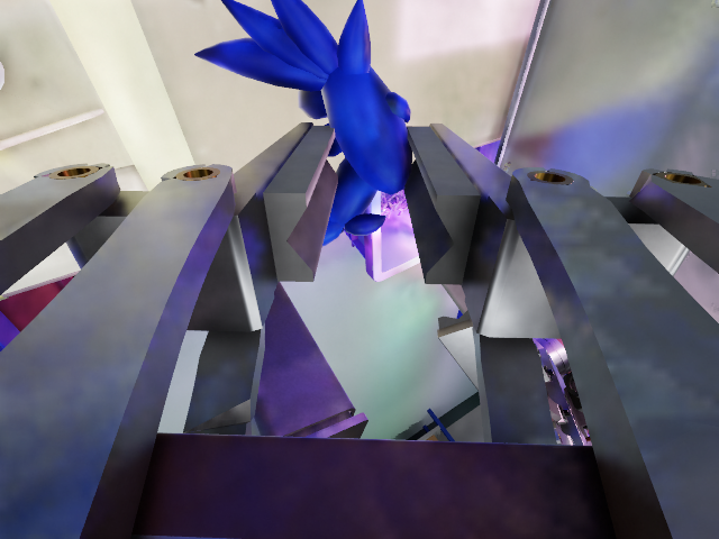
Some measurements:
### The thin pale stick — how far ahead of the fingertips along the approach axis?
approx. 2.7 cm

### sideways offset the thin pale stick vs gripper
left by 13.6 cm

